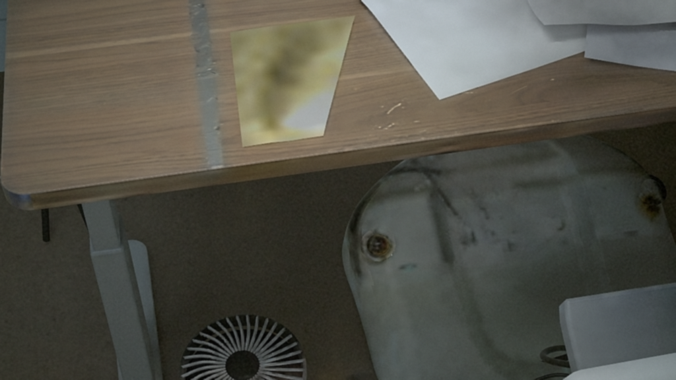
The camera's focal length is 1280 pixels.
Tell which is farther away: pixel [361, 86] or pixel [224, 287].
A) pixel [224, 287]
B) pixel [361, 86]
A
what depth is the gold foil paper at [270, 103] at
A) 0.77 m
B) 1.35 m
B
Distance from camera: which is greater, pixel [199, 277] or pixel [614, 57]?
A) pixel [614, 57]
B) pixel [199, 277]
B
Find the distance between pixel [563, 162] and the camera.
A) 2.27 m
B) 1.37 m
A
